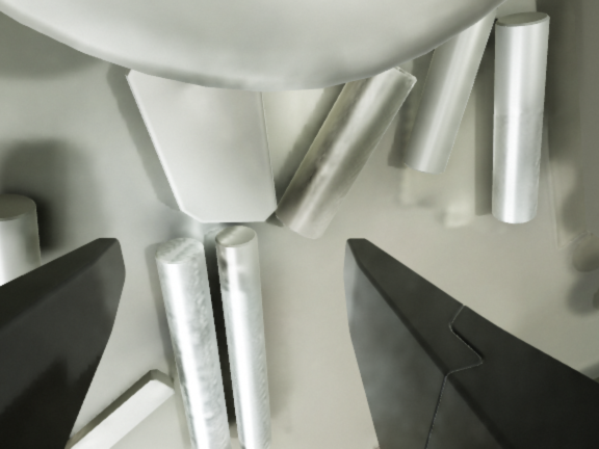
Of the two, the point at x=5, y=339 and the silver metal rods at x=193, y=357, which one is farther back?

the silver metal rods at x=193, y=357

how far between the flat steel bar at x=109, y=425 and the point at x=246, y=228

18.8 cm

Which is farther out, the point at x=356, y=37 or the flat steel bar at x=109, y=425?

the flat steel bar at x=109, y=425

